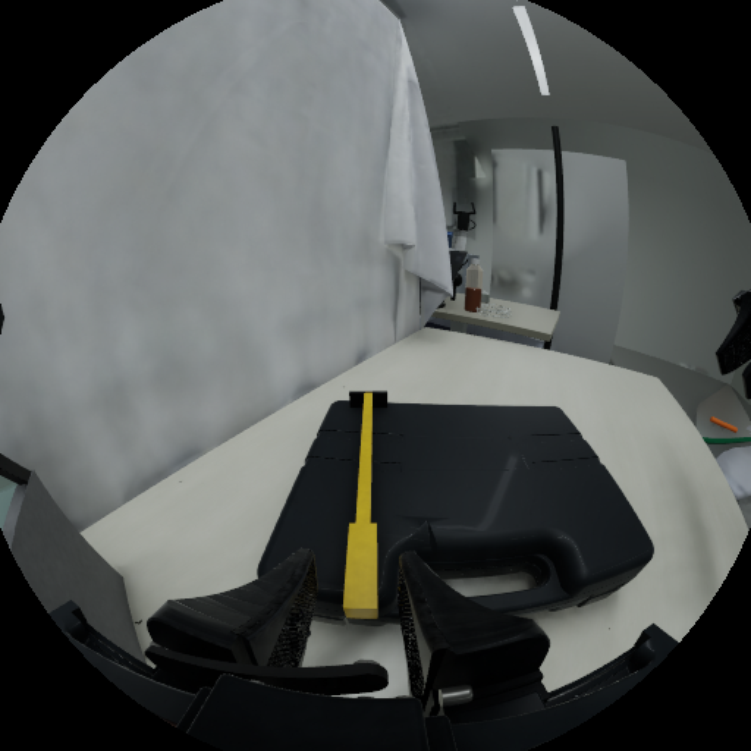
Robot, is the spot at pixel (94,289) under 200 mm from your finger tips?
Answer:
No.
What's the remaining forward stroke to the spot at pixel (302,219)? In millimeters, please.
Answer:
224 mm.
How far forward, along the gripper's axis, is the spot at pixel (81,426) from the tips of the jaws? In millimeters, please.
Answer:
57 mm.
Which side of the fingers is the spot at pixel (81,426) on, and how far over? In millimeters, please.
Answer:
270 mm to the left.
Does the spot at pixel (302,219) lie left or right of the jaws?
Answer:
Left.
